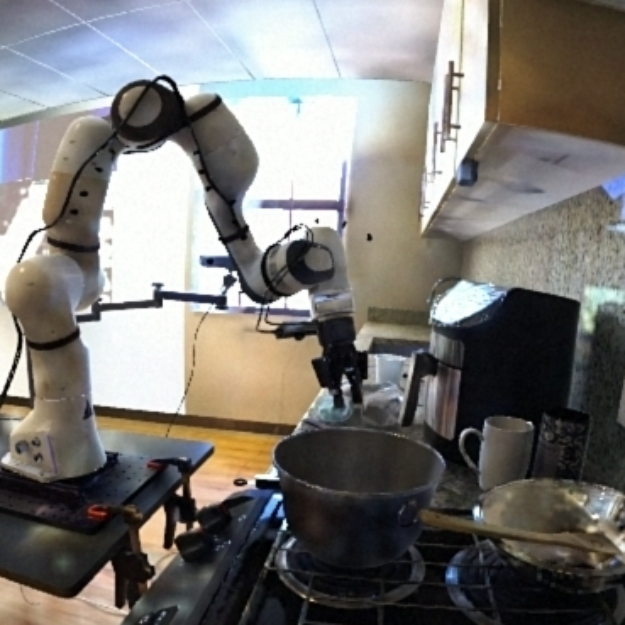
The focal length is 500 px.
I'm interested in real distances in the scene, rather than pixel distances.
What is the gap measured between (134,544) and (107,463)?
23.5 centimetres

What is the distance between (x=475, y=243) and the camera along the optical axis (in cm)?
266.7

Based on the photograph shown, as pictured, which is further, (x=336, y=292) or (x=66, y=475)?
(x=336, y=292)

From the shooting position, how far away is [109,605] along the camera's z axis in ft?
5.074

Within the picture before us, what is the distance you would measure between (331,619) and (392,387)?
813mm

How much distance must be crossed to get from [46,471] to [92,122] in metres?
0.605

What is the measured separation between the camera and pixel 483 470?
30.83 inches

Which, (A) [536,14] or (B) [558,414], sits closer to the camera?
(A) [536,14]

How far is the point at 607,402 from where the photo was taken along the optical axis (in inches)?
30.56

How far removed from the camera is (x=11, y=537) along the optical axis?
641mm

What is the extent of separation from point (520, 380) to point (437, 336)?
19.4 cm

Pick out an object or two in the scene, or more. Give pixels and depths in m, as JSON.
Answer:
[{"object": "cupboard door", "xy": [485, 80], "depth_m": 0.639}, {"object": "wooden spoon", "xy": [463, 524], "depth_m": 0.447}, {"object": "black patterned cup", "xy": [563, 461], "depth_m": 0.704}, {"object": "metal pot", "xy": [356, 508], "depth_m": 0.452}, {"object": "white mug", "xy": [507, 449], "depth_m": 0.750}]

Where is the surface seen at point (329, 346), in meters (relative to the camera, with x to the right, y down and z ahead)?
(0.032, 0.065, 0.956)

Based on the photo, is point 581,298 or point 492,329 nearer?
point 492,329

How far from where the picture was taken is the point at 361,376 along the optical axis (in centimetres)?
100.2

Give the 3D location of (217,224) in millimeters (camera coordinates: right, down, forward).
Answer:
(-179, -168, 931)

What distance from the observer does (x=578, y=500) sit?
574mm

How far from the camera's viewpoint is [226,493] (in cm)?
256.7
